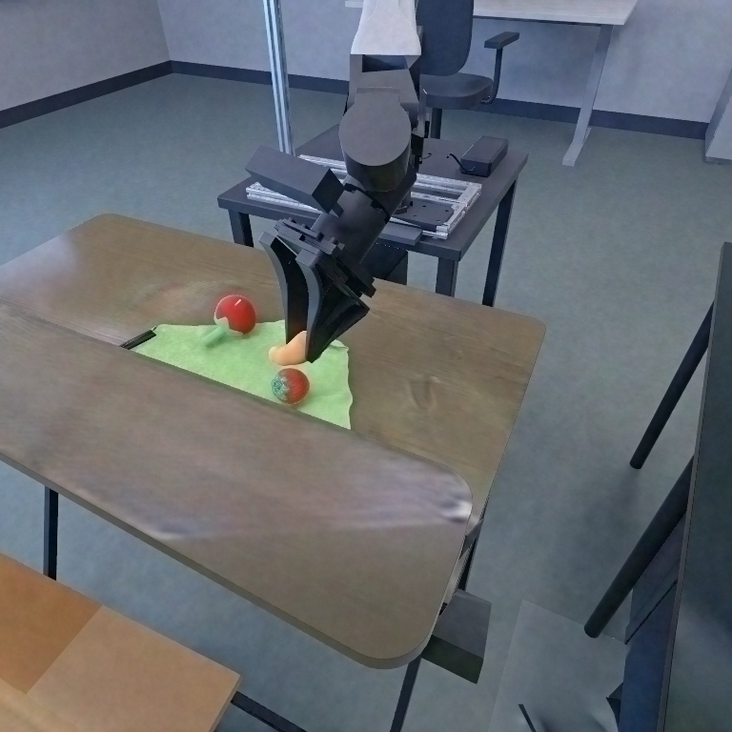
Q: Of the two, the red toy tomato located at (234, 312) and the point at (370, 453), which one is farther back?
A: the red toy tomato located at (234, 312)
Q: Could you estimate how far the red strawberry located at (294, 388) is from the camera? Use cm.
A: 56.1 centimeters
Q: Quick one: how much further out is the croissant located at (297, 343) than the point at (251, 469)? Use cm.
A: 15.9 centimeters
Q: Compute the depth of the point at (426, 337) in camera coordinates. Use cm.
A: 67.9 centimeters
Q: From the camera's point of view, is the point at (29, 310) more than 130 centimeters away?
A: no
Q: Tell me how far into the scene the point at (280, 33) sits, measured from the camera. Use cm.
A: 85.2 centimeters
